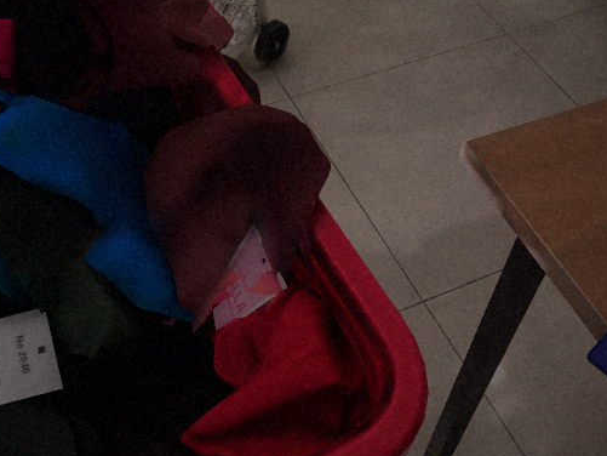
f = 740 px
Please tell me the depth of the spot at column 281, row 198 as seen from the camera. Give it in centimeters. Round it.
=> 39 cm.
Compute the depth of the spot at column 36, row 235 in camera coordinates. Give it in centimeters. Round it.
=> 37 cm.
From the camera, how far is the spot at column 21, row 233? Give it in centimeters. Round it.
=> 36 cm.
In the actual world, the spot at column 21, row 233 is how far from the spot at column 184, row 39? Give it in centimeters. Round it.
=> 16 cm.
